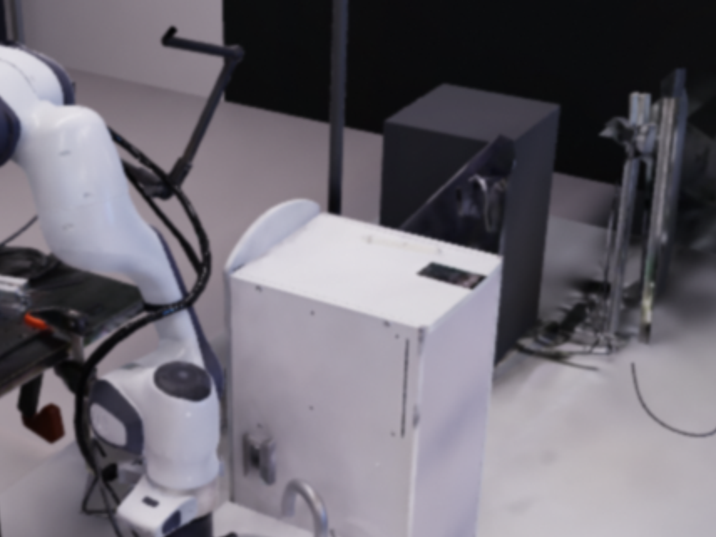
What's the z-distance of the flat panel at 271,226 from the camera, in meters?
1.84
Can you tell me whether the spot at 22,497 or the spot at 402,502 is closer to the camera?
spot at 402,502
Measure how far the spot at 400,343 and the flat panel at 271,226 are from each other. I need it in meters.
0.29
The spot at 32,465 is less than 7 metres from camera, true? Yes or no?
yes
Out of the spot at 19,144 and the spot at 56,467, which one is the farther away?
spot at 56,467
